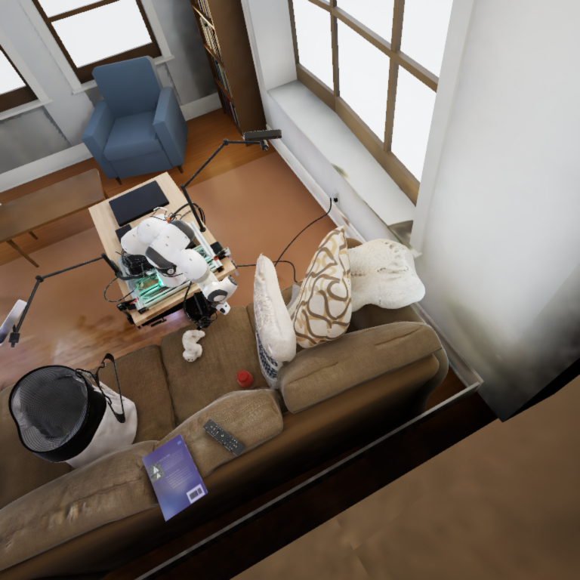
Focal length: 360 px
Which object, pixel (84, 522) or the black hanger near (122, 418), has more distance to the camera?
the black hanger near (122, 418)
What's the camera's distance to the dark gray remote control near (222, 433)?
about 1.34 meters
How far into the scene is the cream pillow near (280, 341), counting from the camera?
about 1.52 meters
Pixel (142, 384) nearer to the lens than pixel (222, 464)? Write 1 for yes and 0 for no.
0
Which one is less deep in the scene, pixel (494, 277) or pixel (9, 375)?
pixel (494, 277)
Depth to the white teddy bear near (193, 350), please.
about 1.95 meters
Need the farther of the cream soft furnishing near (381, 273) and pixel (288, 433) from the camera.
the cream soft furnishing near (381, 273)
